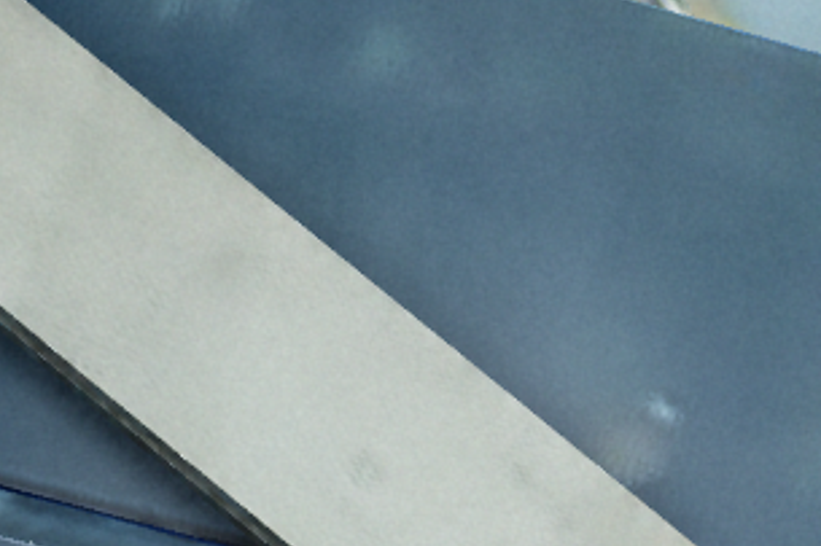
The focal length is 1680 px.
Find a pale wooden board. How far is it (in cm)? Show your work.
Position in the image: (222, 267)
Edge pixels: (142, 433), (309, 231)
Size in pixels = sqrt((309 - 142)**2 + (433 - 231)**2) = 262 px
Actual size ~ 6.3 cm
Distance = focal length * actual size / size in pixels = 1680 * 6.3 / 262 = 40.4 cm
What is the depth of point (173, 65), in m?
0.446
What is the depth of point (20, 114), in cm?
40.5
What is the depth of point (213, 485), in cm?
39.6
